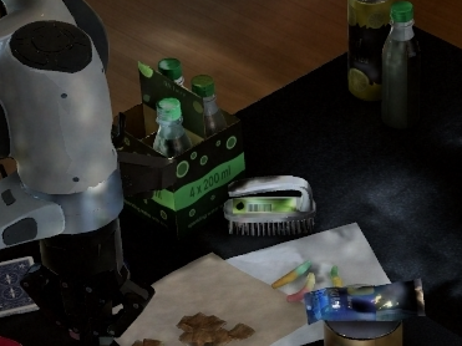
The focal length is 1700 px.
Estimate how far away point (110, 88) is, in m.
3.547
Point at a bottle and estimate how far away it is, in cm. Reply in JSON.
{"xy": [407, 101], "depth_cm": 209.2}
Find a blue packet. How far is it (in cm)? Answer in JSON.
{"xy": [369, 305], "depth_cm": 172.3}
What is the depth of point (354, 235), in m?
1.937
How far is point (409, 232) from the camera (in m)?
1.945
